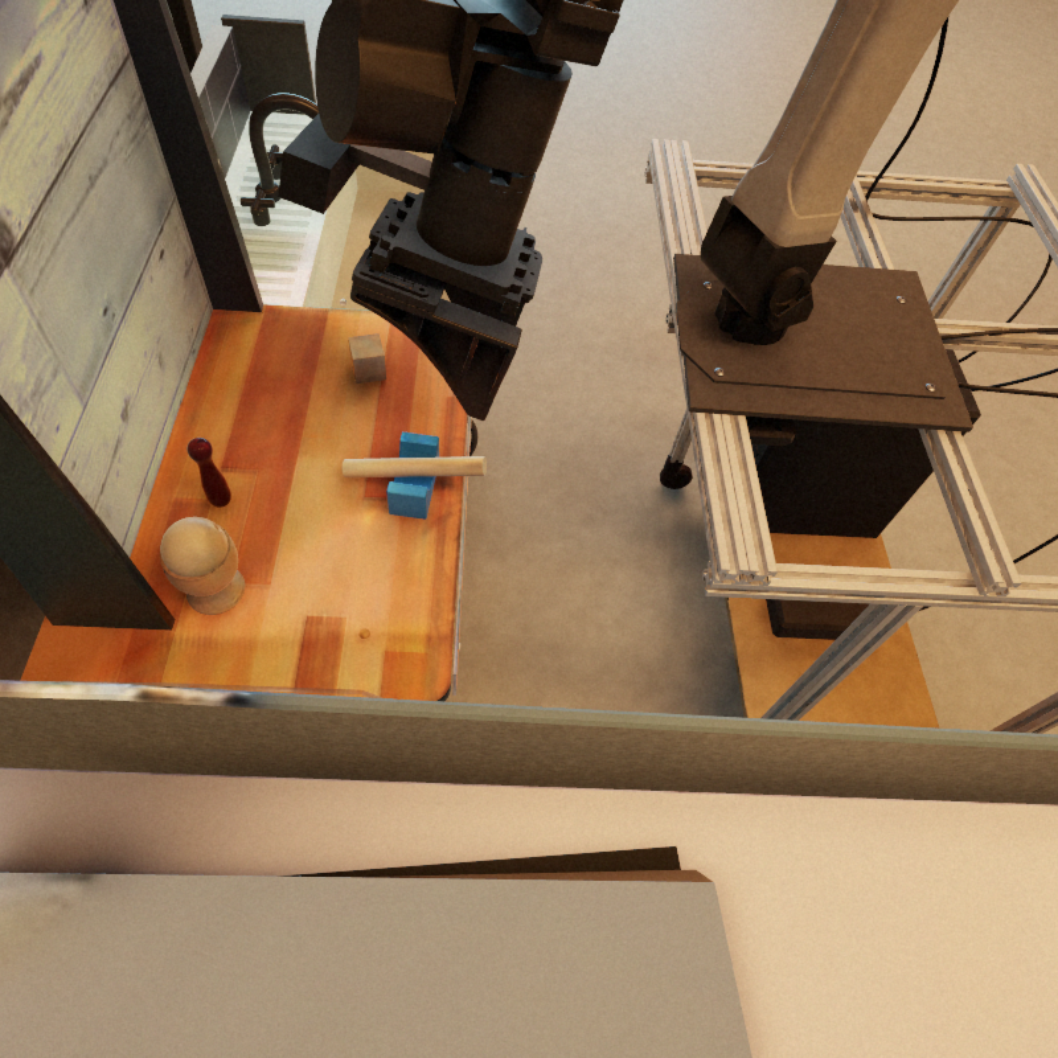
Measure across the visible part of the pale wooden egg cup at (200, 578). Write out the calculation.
Physical size ≈ 4.3 cm
Opposite edges: (178, 589), (237, 561)
Size in the image = √((237 - 178)² + (589 - 561)²) = 65 px
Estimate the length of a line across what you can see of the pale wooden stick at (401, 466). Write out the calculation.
Physical size ≈ 11.7 cm
Opposite edges: (342, 468), (486, 465)
Size in the image = √((486 - 342)² + (468 - 465)²) = 144 px
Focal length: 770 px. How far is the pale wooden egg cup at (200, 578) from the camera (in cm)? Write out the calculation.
Distance = focal length · physical size / size in the image = 770 · 4.3 / 65 = 50.9 cm
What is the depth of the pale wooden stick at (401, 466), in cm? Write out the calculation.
Distance = focal length · physical size / size in the image = 770 · 11.7 / 144 = 62.6 cm
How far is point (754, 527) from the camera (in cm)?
56.5
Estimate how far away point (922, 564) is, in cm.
127.5
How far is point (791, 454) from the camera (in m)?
0.93
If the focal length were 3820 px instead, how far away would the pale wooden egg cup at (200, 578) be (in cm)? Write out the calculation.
Distance = focal length · physical size / size in the image = 3820 · 4.3 / 65 = 252.7 cm
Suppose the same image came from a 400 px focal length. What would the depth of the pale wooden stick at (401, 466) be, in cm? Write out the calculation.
Distance = focal length · physical size / size in the image = 400 · 11.7 / 144 = 32.5 cm
